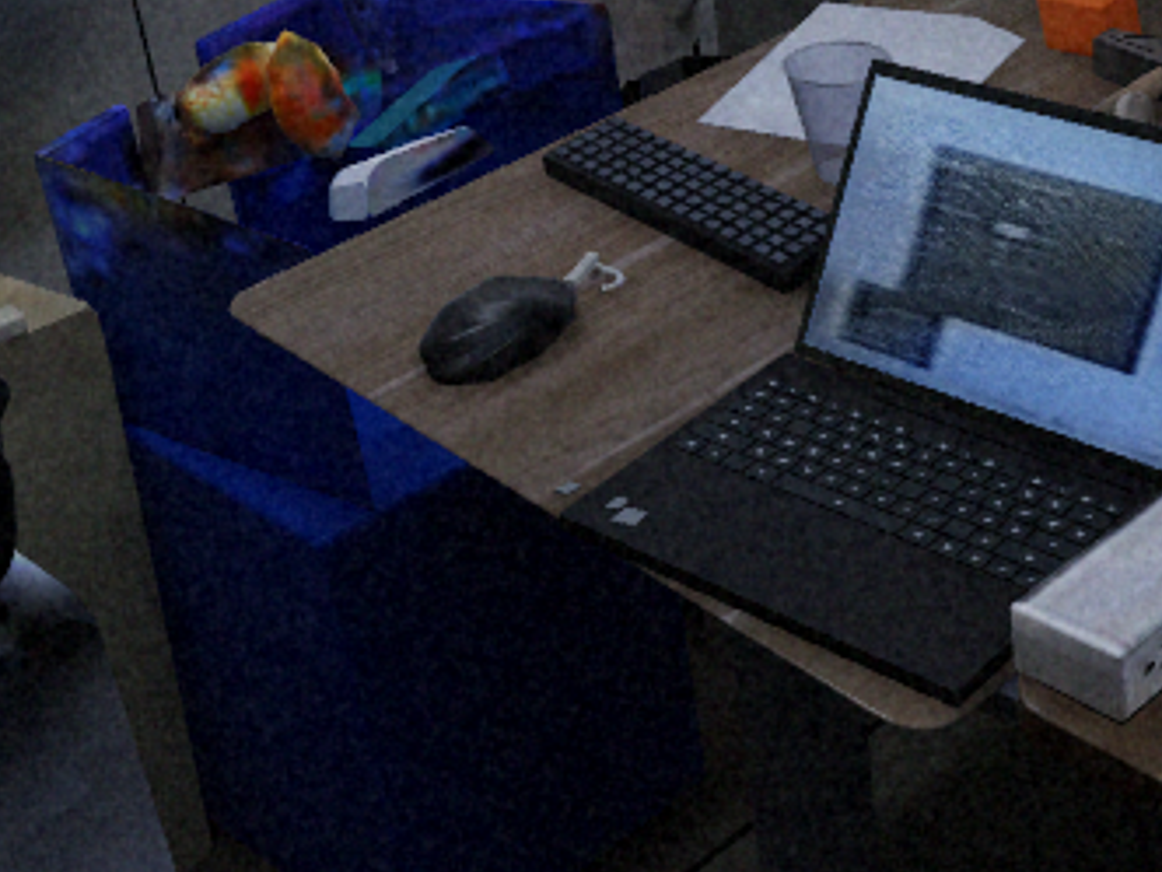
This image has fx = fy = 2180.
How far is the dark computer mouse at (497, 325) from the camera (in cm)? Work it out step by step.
True size ≈ 11.8 cm
Edges: (423, 366), (567, 287)
Apparent size = √((567 - 423)² + (366 - 287)²) = 164 px
Distance = focal length · true size / apparent size = 2180 · 11.8 / 164 = 156.9 cm
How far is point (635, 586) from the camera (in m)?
2.197
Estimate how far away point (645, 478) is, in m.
1.381
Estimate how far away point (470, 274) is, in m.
1.659
